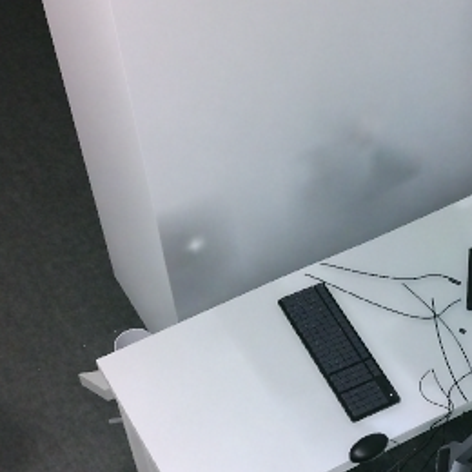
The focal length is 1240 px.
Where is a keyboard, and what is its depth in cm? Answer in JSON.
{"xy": [302, 311], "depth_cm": 324.2}
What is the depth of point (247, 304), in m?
3.280
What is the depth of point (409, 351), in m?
3.175
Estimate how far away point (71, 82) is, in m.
3.562
